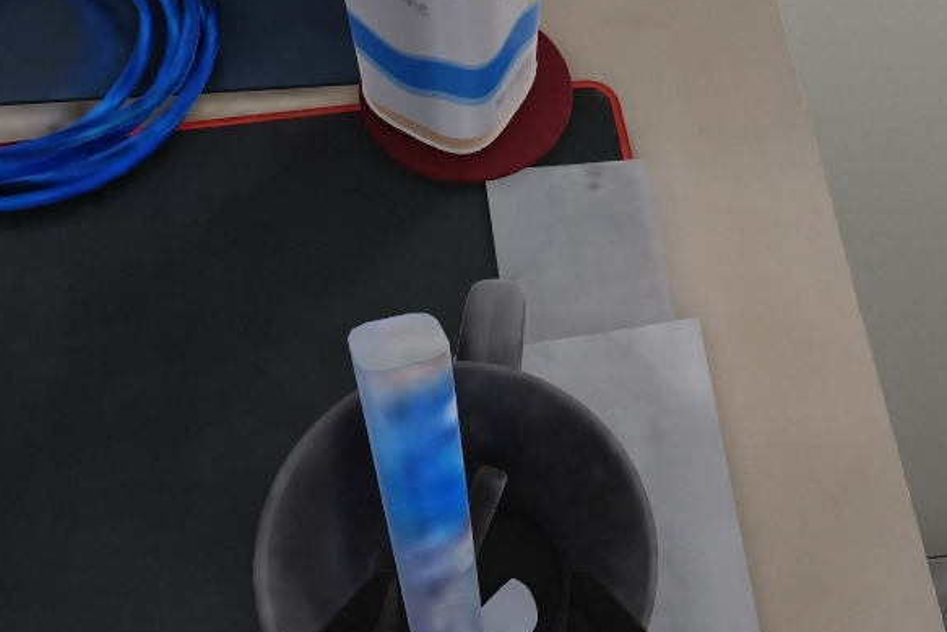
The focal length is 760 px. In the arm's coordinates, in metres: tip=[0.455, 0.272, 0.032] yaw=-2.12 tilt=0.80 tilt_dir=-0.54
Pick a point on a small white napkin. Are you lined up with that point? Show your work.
Small white napkin: at (579, 273)
Spot straight below the gripper: (483, 623)
Gap right in the picture ≈ 0.034 m
Gap up in the picture ≈ 0.128 m
Picture right, in the arm's axes = (cos(yaw), sin(yaw)) = (cos(-2.12), sin(-2.12)) = (-0.522, -0.853)
Picture up, in the arm's axes = (-sin(yaw), cos(yaw)) = (0.853, -0.522)
Move = gap right × picture right + gap up × picture up = 0.034 × (-0.522, -0.853) + 0.128 × (0.853, -0.522) = (0.091, -0.096) m
New position = tip + move = (0.455, 0.272) + (0.091, -0.096) = (0.546, 0.176) m
Distance to move = √(0.091² + (-0.096)²) = 0.132 m
Lined up (within 0.02 m)? 0.132 ≥ 0.02, so no
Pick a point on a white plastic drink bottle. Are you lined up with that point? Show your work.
White plastic drink bottle: at (455, 59)
Spot straight below the gripper: (483, 623)
Gap right in the picture ≈ -0.010 m
Gap up in the picture ≈ 0.174 m
Picture right, in the arm's axes = (cos(yaw), sin(yaw)) = (cos(-2.12), sin(-2.12)) = (-0.522, -0.853)
Picture up, in the arm's axes = (-sin(yaw), cos(yaw)) = (0.853, -0.522)
Move = gap right × picture right + gap up × picture up = -0.010 × (-0.522, -0.853) + 0.174 × (0.853, -0.522) = (0.154, -0.082) m
New position = tip + move = (0.455, 0.272) + (0.154, -0.082) = (0.609, 0.190) m
Distance to move = √(0.154² + (-0.082)²) = 0.174 m
Lined up (within 0.02 m)? 0.174 ≥ 0.02, so no
